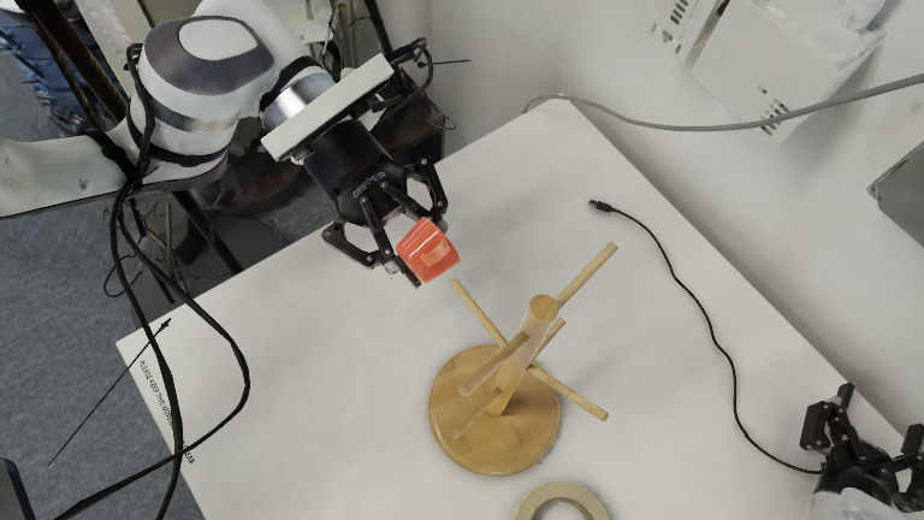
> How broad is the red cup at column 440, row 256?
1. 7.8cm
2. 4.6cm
2. 4.6cm
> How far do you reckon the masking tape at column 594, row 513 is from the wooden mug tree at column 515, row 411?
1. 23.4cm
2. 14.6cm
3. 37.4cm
2. 14.6cm
